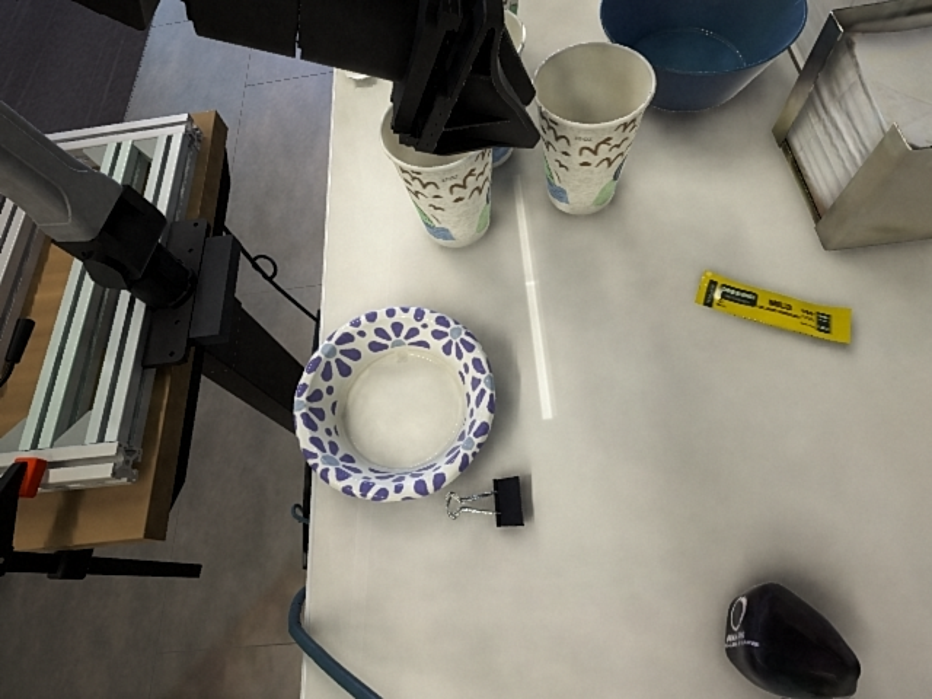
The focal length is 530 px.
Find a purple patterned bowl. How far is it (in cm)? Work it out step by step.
Position in the image: (376, 415)
Edge pixels: (294, 404), (494, 404)
Size in pixels = 494 - 294 = 200 px
Real size: about 14.9 cm
Depth = focal length * real size / size in pixels = 530 * 14.9 / 200 = 39.5 cm
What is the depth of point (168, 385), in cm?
60.2
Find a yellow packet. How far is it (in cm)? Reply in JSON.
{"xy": [714, 289], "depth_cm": 42.3}
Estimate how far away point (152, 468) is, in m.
0.56
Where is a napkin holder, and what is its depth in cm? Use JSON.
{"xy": [862, 206], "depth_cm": 37.9}
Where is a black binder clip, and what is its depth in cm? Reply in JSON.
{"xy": [513, 511], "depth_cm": 36.3}
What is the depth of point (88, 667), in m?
1.17
